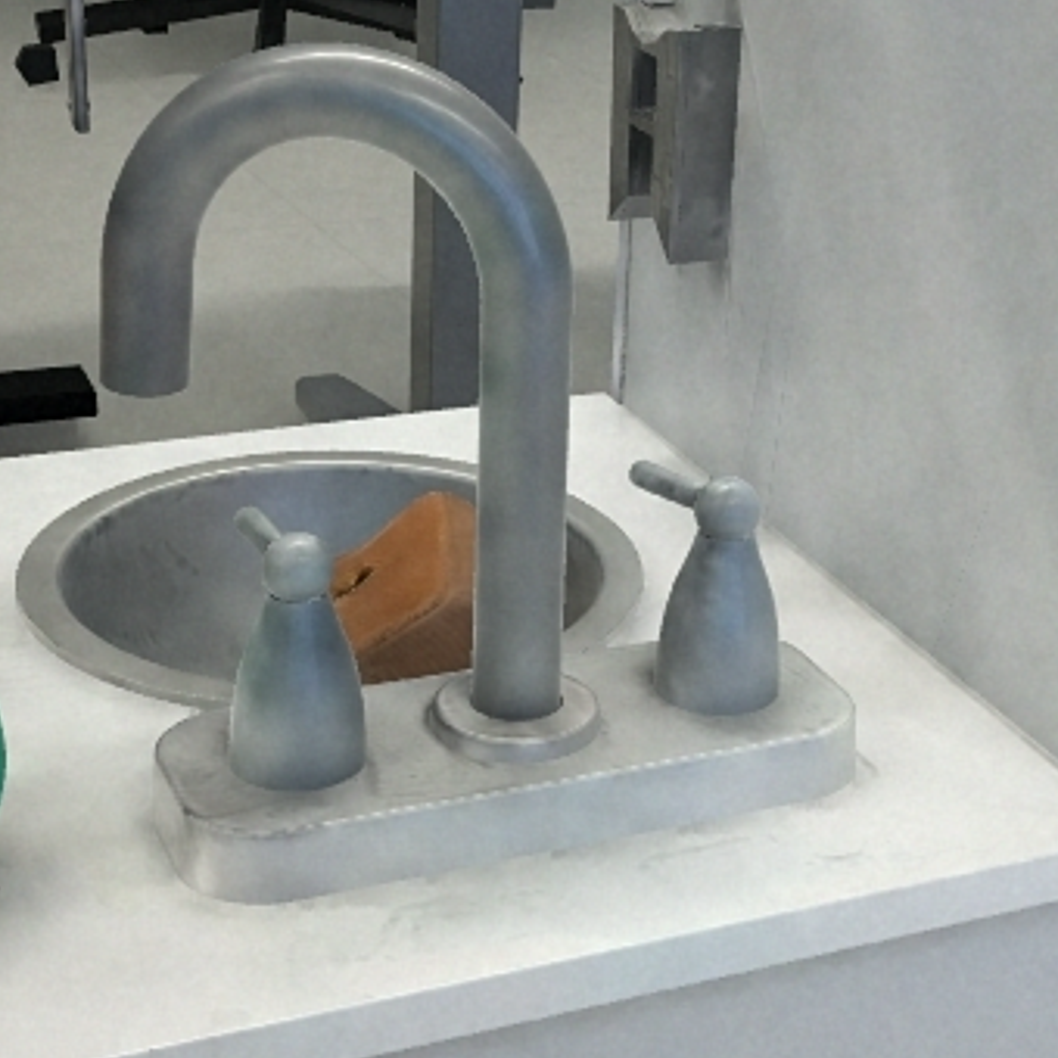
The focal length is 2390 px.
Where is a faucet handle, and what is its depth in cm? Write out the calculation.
Pixel: (272, 745)
Edge pixels: (297, 532), (297, 789)
Size in the image = 789 − 532 = 257 px
True size ≈ 5.4 cm
Depth = focal length × true size ÷ size in the image = 2390 × 5.4 ÷ 257 = 50.2 cm
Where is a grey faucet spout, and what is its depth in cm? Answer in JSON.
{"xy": [250, 88], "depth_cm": 48.3}
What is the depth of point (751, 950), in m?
0.494
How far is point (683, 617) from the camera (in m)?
0.540
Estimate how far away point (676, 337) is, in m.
0.734
